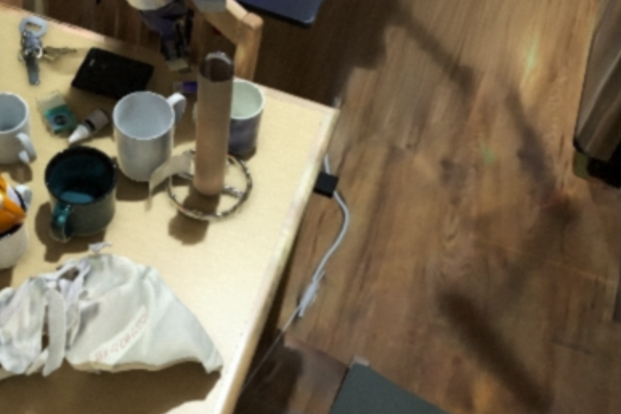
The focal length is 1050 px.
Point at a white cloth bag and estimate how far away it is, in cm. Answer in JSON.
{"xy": [98, 328], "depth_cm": 132.3}
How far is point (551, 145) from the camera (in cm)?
274.6
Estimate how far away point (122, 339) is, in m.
1.327
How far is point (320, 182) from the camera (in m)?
2.570
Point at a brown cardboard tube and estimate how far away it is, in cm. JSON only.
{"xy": [217, 98], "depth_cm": 140.0}
